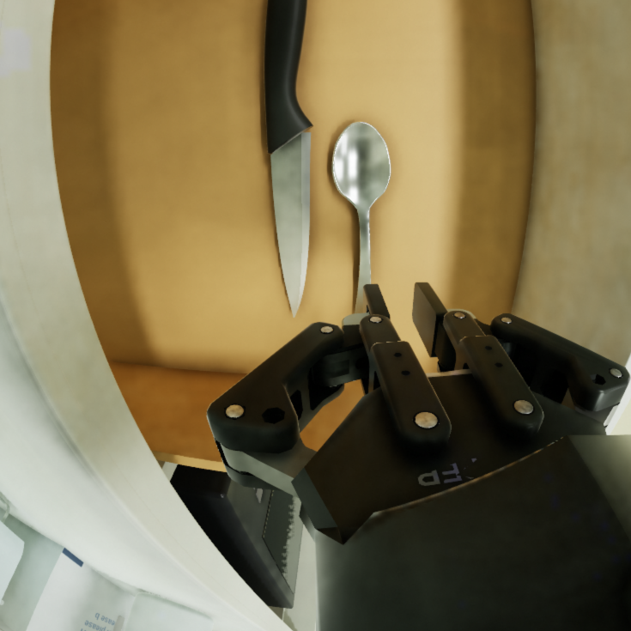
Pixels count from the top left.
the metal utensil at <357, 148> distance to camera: 18.6 centimeters
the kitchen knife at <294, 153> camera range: 18.7 centimeters
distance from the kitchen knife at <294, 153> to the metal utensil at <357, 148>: 3.9 centimeters
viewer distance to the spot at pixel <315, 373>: 12.2 centimeters
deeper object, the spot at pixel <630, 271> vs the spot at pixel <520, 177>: the spot at pixel <520, 177>
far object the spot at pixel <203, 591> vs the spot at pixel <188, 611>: the spot at pixel <188, 611>
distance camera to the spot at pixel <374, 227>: 21.4 centimeters
